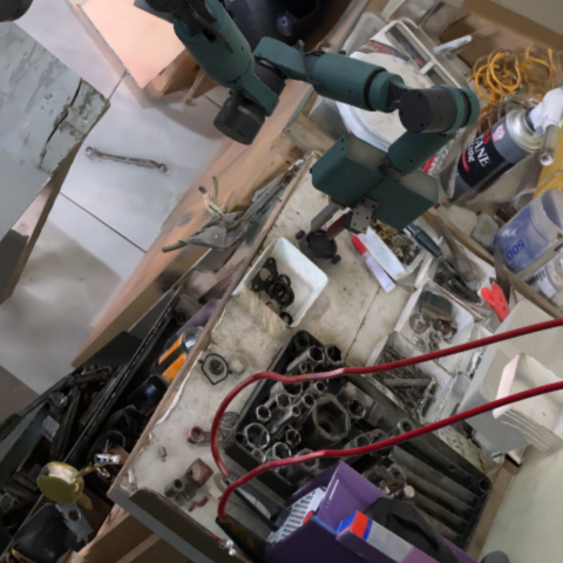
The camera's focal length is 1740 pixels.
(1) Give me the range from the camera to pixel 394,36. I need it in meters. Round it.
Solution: 2.6 m
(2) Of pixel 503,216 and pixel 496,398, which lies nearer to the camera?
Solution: Pixel 496,398
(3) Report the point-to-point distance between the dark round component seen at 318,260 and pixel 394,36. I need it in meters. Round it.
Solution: 0.4 m
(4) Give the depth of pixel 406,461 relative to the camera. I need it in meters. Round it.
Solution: 2.3 m
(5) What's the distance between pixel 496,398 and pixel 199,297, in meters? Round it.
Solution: 0.6 m
